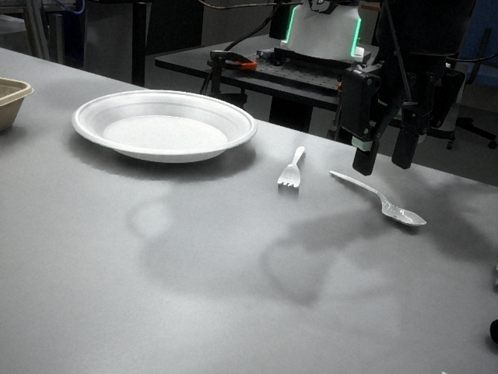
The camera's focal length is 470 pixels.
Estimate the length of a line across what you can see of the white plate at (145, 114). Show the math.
True span ≈ 21.6 cm
Edges: (72, 126), (257, 126)
Span in the image = 257 - 72 = 185 px
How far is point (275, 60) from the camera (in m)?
1.004
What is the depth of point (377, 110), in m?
0.436
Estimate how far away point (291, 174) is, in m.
0.526
